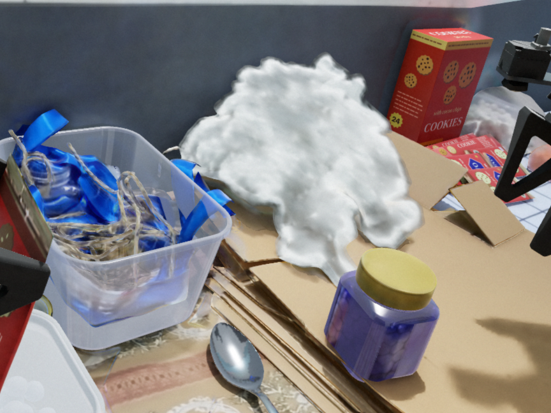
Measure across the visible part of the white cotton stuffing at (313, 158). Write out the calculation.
True span ≈ 25.1 cm
Opposite edges: (232, 81), (401, 243)
Span in pixels = √((401 − 232)² + (243 − 81)²) = 234 px
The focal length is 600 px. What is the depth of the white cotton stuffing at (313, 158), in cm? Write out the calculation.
Depth = focal length × true span ÷ span in pixels = 600 × 25.1 ÷ 234 = 64.4 cm
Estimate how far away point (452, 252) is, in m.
0.66
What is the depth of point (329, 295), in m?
0.55
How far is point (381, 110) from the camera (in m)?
0.90
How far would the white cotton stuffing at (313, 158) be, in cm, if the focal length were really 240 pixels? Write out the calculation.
Depth = focal length × true span ÷ span in pixels = 240 × 25.1 ÷ 234 = 25.7 cm
